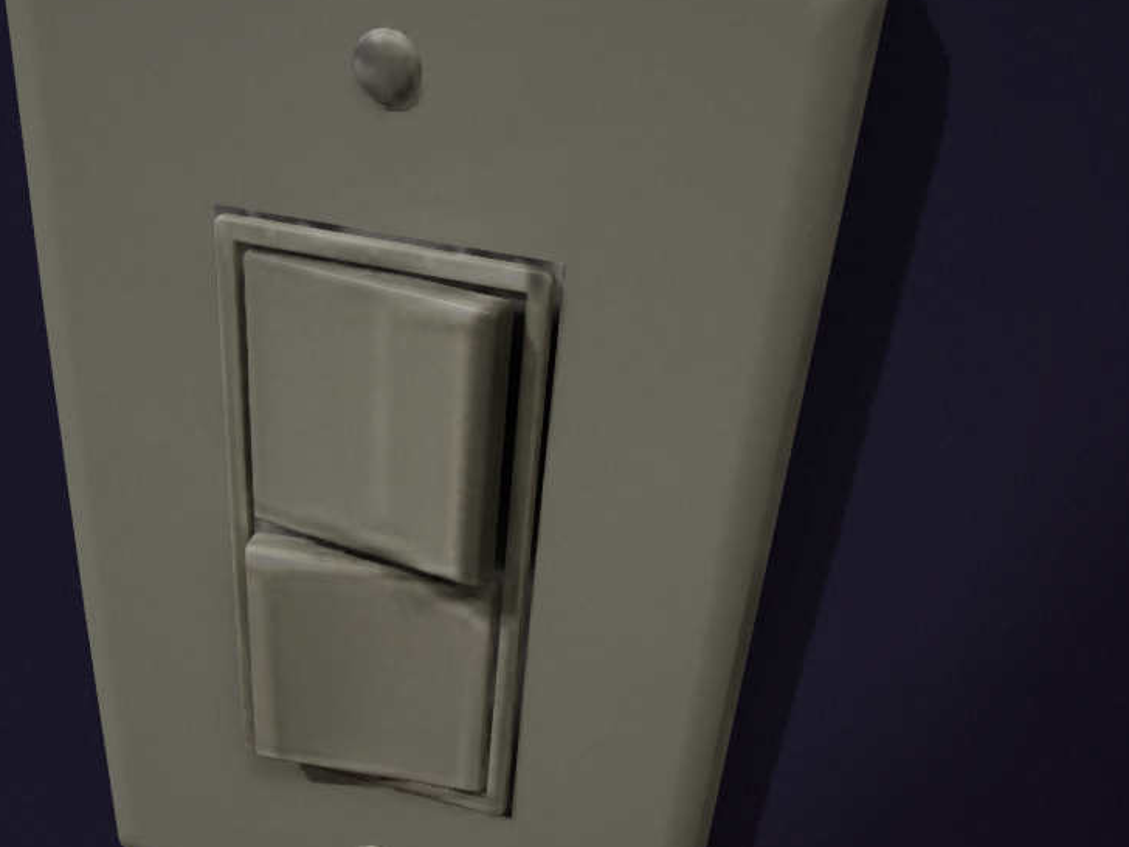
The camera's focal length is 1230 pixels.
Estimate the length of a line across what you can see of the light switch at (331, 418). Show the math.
Physical span ≈ 7.8 cm
Endpoints: (54, 389), (787, 468)
Span in the image = √((787 - 54)² + (468 - 389)²) = 737 px
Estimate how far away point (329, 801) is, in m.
0.153
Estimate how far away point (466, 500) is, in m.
0.119
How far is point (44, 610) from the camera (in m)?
0.165
